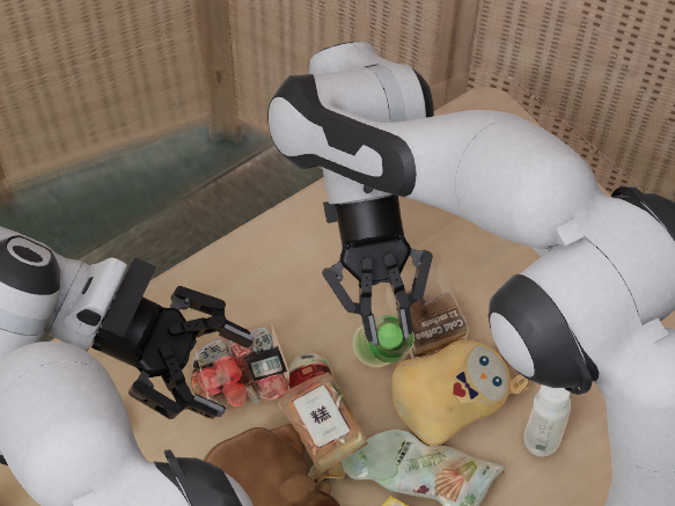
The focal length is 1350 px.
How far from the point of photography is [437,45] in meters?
2.331

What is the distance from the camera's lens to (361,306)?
1.593 m

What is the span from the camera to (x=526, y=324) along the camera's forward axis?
1160 millimetres

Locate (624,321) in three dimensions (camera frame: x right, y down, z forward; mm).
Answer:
(252, 60, 1172)

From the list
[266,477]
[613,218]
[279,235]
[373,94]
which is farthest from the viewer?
[279,235]

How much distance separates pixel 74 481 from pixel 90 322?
37.8cm

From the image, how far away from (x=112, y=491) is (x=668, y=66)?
136.8 centimetres

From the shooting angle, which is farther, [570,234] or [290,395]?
[290,395]

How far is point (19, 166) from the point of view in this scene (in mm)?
2823

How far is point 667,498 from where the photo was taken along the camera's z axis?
1233mm

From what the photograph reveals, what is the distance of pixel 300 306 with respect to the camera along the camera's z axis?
1.901 m

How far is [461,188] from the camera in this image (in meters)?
1.257

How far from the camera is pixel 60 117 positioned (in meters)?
2.735

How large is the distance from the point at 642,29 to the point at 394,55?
19.19 inches

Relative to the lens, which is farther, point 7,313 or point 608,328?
point 7,313

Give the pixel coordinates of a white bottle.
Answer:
(551, 422)

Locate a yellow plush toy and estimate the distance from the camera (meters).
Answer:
(463, 398), 1.761 meters

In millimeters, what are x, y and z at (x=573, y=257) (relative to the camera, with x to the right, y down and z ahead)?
(208, 4, 1182)

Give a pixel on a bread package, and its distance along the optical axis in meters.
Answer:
(337, 432), 1.709 meters

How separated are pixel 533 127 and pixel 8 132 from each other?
169.9cm
